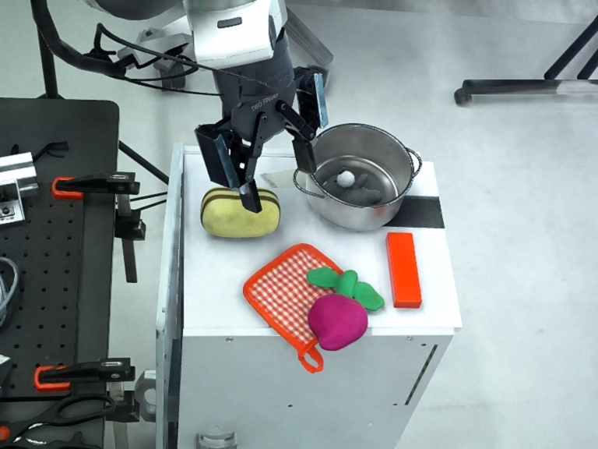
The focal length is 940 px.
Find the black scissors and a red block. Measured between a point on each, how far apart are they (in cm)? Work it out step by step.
Black scissors: at (7, 433), depth: about 100.4 cm
Red block: at (398, 270), depth: about 103.4 cm
Offset in the image plane: about 45.3 cm
Depth offset = 103.4 - 100.4 = 3.0 cm
Total distance = sqrt(offset in the image plane^2 + depth offset^2) = sqrt(45.3^2 + 3.0^2) = 45.4 cm
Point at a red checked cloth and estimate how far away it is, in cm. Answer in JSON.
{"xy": [281, 294], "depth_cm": 100.9}
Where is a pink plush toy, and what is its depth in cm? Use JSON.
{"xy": [337, 311], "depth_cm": 95.6}
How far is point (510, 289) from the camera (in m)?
2.062
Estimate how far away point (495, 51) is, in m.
2.511
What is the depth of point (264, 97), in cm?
85.1
